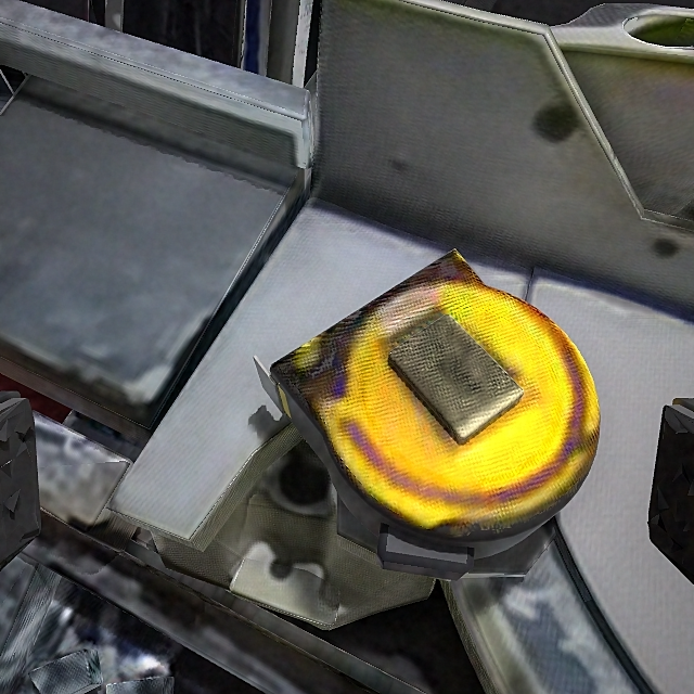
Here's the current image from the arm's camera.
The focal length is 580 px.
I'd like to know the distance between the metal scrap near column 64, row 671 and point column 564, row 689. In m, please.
0.182m
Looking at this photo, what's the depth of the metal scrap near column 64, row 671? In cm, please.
22.2cm
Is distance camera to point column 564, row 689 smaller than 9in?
Yes
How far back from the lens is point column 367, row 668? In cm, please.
23.4cm
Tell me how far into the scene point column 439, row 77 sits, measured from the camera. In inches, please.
6.7in
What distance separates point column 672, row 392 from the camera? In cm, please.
18.4cm
